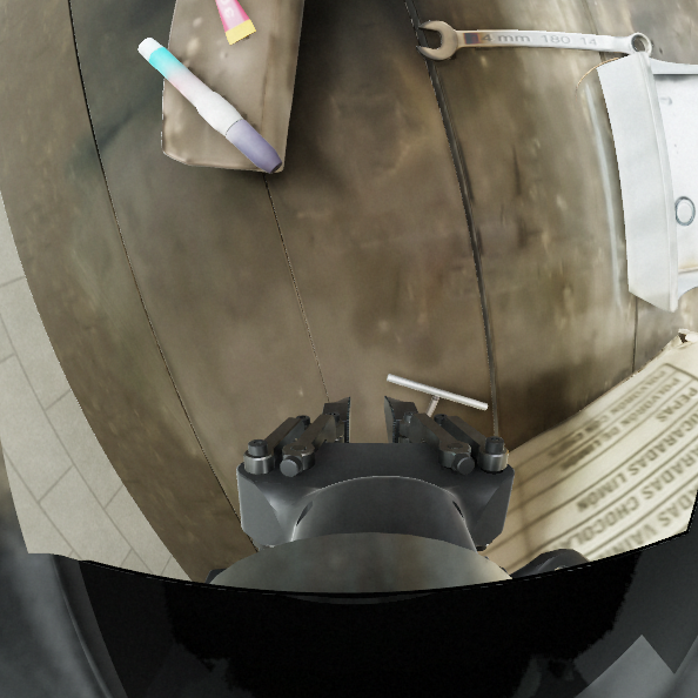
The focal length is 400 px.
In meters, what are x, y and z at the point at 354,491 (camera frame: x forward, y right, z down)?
(0.093, 0.002, 0.034)

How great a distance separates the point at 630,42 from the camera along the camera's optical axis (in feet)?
0.662

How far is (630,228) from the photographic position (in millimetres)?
251

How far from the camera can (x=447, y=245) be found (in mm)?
303

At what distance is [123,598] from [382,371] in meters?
0.341

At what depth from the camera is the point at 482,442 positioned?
13.1 centimetres

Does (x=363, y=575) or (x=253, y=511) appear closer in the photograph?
(x=363, y=575)

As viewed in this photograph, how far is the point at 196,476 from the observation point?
0.431 m

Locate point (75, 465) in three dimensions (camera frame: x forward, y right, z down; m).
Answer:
(1.044, -0.867, 0.388)

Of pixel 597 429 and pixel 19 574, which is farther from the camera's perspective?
pixel 597 429

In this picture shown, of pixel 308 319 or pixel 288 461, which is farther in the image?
pixel 308 319

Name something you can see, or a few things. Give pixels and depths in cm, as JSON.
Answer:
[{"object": "metal rod", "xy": [483, 405], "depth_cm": 35.1}, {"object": "silver combination wrench", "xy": [445, 33], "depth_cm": 22.8}]

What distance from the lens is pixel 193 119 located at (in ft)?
0.699

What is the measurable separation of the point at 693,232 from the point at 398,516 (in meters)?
0.386

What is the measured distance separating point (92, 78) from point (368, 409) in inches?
16.23

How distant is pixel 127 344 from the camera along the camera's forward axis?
367mm

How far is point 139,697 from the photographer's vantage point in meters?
0.016

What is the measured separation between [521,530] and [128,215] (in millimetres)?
422
